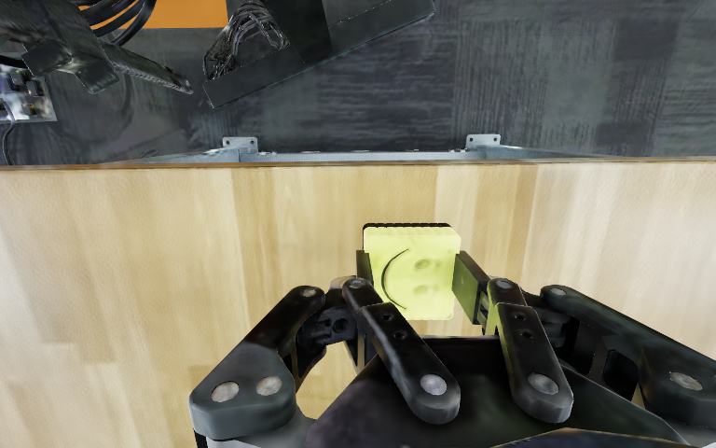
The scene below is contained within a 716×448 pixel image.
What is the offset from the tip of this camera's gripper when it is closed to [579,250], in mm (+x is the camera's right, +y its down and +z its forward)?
(129, -5, 47)

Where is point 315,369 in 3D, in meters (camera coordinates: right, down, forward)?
(-0.034, 0.115, 0.246)

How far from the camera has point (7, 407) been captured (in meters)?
0.25

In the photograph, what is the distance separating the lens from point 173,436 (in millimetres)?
264

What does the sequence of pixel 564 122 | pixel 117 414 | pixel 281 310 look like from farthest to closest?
pixel 564 122, pixel 117 414, pixel 281 310

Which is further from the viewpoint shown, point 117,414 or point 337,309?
point 117,414

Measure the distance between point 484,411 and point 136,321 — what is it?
0.833ft

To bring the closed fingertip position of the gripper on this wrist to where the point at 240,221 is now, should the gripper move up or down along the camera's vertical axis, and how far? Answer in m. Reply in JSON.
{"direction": "up", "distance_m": 0.025}

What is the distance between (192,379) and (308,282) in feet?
0.42

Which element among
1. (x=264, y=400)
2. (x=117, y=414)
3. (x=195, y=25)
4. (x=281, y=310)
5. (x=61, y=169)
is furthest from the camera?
(x=195, y=25)

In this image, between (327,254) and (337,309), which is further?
(327,254)

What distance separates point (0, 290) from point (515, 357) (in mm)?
331

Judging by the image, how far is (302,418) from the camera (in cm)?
7.6

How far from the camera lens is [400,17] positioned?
75.8 cm

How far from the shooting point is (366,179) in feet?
0.67

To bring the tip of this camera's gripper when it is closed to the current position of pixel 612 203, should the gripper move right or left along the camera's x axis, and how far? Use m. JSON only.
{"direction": "right", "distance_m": 0.145}

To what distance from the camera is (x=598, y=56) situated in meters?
0.85

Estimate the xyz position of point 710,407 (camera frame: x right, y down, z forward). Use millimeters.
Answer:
(82, 43, 72)

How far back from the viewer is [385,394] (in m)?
0.08

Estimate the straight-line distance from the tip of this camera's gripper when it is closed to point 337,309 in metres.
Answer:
0.07

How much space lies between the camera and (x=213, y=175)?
20.1 centimetres

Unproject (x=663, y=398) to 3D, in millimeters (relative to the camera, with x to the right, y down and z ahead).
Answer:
(76, 43, 77)

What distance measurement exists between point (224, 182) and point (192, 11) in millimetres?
875

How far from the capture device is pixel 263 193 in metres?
0.20

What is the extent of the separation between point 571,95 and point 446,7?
0.43 metres

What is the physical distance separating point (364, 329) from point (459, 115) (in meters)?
0.91

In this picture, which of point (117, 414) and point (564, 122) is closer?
point (117, 414)
